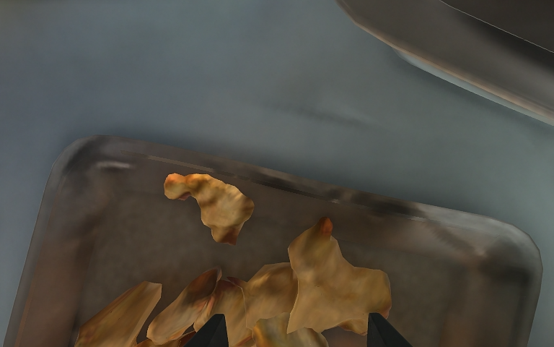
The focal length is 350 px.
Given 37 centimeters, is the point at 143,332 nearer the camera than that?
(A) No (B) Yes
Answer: (B) Yes
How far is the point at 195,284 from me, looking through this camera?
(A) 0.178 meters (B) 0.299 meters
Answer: (A) 0.178 meters
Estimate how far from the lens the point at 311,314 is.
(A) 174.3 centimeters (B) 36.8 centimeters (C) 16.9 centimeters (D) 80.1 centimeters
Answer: (C) 16.9 centimeters
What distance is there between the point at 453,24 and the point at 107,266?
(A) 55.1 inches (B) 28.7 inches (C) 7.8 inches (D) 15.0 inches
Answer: (C) 7.8 inches
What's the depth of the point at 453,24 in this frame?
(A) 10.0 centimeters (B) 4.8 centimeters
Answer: (A) 10.0 centimeters
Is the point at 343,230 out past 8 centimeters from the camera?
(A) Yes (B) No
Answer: (A) Yes
